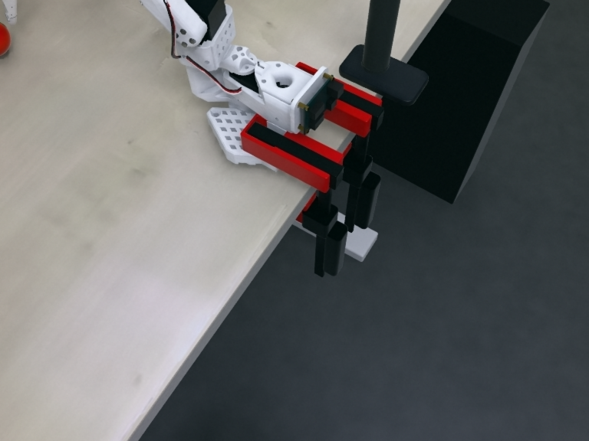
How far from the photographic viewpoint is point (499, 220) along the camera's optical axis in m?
1.381

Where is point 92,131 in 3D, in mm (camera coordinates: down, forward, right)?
(-86, 591, -194)

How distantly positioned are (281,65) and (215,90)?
0.073 meters

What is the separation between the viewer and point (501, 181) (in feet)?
4.691

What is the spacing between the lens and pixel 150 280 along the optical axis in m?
0.516

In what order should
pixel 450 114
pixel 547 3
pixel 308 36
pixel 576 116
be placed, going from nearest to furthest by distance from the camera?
pixel 308 36, pixel 547 3, pixel 450 114, pixel 576 116

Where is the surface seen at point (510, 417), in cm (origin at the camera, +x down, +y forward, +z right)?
(37.8, 117.7, 41.3)

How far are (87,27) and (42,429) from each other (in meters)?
0.415

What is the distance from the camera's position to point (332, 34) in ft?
2.130

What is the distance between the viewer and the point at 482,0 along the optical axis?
1010 millimetres

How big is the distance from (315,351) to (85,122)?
2.553 feet

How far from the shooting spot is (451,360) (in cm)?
123.0

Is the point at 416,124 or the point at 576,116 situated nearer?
the point at 416,124

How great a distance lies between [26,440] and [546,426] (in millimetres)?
1010

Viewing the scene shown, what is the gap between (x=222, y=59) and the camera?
1.713 ft

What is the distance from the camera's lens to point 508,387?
3.949 ft

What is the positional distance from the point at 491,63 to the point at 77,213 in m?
0.749

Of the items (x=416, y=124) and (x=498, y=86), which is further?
(x=416, y=124)

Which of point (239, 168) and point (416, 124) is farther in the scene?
point (416, 124)

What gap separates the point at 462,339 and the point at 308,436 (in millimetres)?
368

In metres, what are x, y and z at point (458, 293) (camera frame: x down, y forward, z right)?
(0.155, 1.298, 0.346)

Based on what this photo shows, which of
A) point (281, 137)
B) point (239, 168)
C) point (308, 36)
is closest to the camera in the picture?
point (281, 137)

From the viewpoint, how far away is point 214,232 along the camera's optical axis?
537 mm
